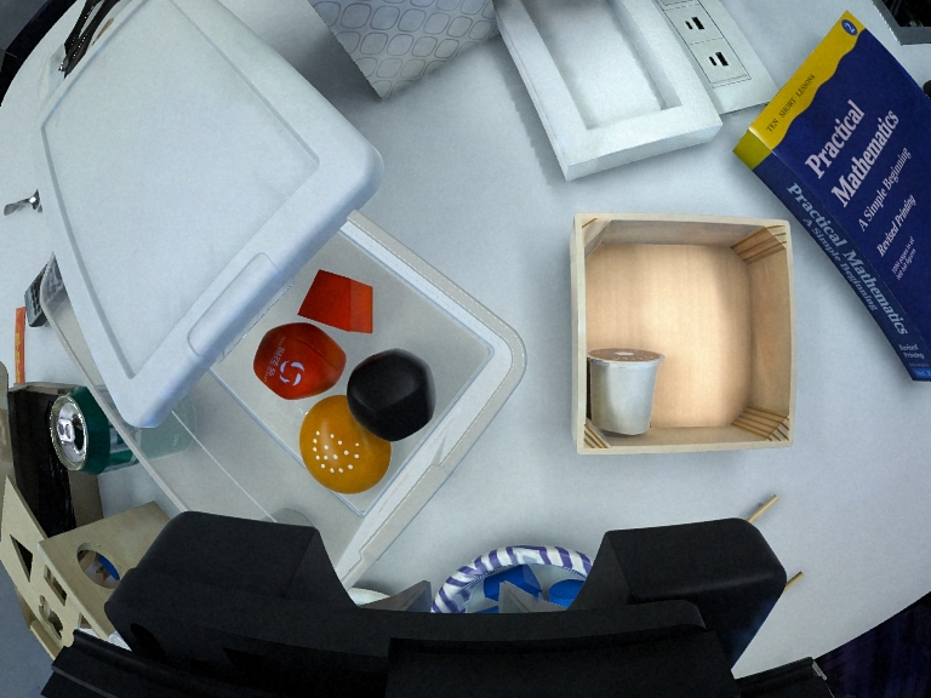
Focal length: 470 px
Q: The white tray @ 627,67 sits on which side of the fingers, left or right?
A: right
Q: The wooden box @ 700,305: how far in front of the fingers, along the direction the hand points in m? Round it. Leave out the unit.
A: 0.17
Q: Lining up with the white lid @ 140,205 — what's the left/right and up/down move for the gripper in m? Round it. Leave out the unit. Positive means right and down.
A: -0.20, -0.13
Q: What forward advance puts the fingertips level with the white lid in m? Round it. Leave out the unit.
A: 0.13
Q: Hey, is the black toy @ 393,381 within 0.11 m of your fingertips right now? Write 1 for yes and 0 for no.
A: 0
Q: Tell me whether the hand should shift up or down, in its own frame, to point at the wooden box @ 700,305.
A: up
